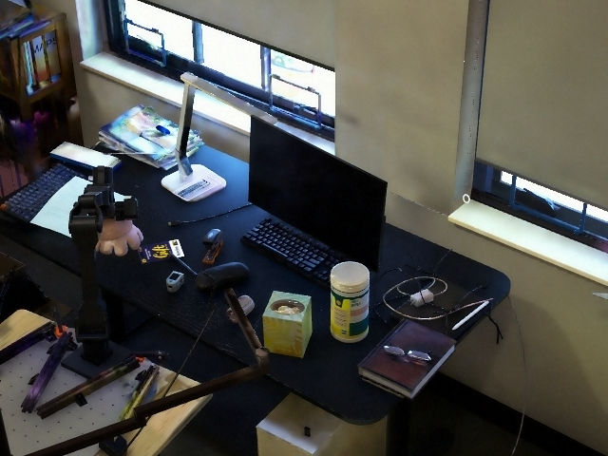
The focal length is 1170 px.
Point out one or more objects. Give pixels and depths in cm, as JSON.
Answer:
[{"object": "wipes canister", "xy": [353, 325], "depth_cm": 326.5}, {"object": "keyboard", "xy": [18, 213], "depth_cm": 377.1}, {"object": "monitor", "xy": [328, 185], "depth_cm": 342.5}, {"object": "patterned tissue box", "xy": [292, 317], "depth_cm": 319.7}, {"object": "dark book", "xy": [408, 337], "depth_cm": 324.3}, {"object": "white desk lamp", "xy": [185, 174], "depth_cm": 395.9}]

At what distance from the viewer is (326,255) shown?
11.718ft

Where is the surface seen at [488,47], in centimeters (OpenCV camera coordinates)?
(53.9, -52.5, 340.8)

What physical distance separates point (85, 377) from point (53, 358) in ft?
0.37

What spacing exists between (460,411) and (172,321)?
1.23 meters

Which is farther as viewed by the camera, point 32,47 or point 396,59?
point 32,47

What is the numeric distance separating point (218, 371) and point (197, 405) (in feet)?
3.98

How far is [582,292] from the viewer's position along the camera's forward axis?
3.53 metres

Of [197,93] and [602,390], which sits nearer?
[602,390]

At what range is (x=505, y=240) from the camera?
142.00 inches

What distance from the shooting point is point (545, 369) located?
3781mm

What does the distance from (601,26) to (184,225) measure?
4.757 ft

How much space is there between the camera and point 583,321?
3.58 m

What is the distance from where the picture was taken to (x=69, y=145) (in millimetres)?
4149

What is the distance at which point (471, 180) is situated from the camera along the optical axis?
3.75 metres

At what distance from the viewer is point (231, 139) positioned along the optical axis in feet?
13.98

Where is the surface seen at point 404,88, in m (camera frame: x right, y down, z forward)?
(0.310, -0.431, 3.615)

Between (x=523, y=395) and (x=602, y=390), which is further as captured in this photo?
(x=523, y=395)
